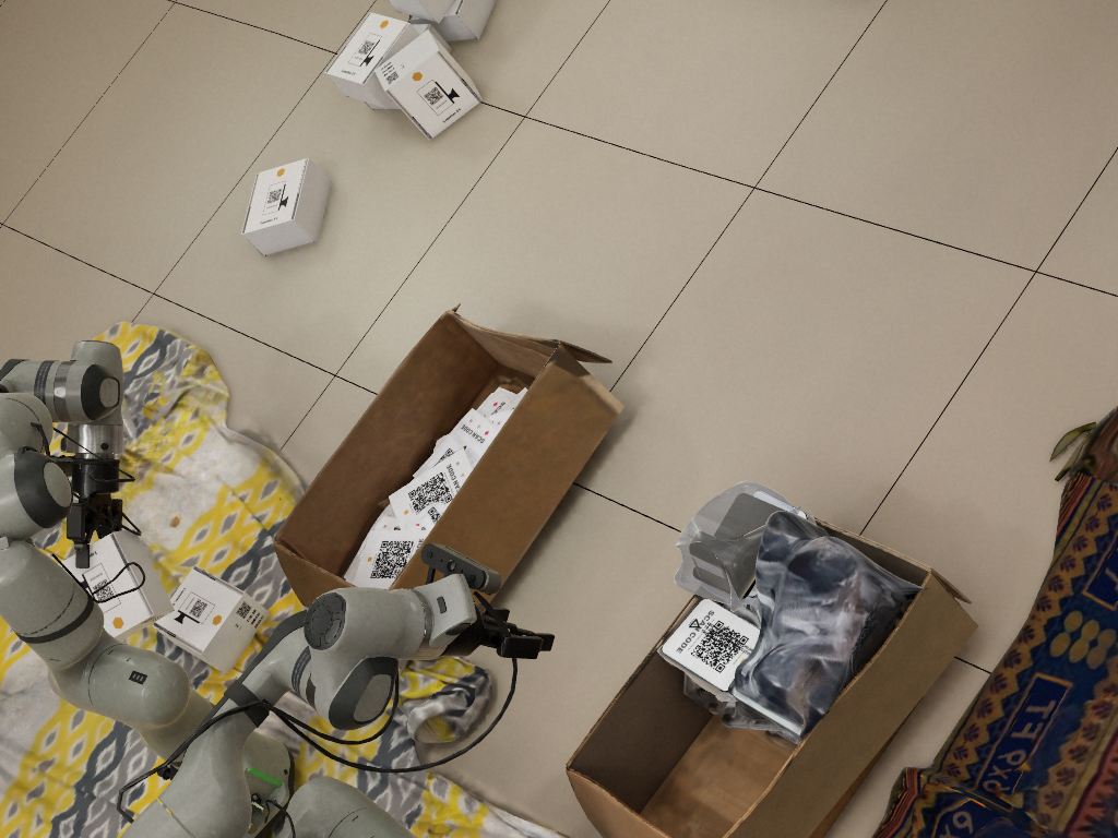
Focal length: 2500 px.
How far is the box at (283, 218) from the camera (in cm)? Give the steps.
Real span: about 17.8 cm
Edges: (275, 252), (298, 160)
Apparent span = sqrt((298 - 275)^2 + (252 - 160)^2) = 95 px
Distance = focal length * real span / apparent span = 2500 * 17.8 / 95 = 468.4 cm
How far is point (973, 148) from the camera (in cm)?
387.8
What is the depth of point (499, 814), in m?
3.644
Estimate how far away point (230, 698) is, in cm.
309.8
